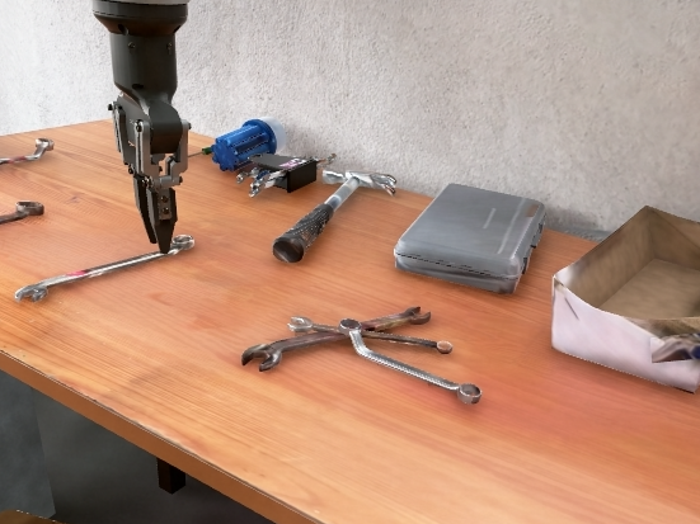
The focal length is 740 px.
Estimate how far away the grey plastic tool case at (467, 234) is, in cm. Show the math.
Physical size ≈ 13.1 cm
Endpoints: (413, 222), (532, 250)
Size in pixels = √((532 − 413)² + (250 − 222)²) = 122 px
Depth = focal length × physical size / size in pixels = 740 × 13.1 / 122 = 79.5 cm
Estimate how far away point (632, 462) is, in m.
0.51
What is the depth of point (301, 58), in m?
1.05
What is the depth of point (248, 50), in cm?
110.0
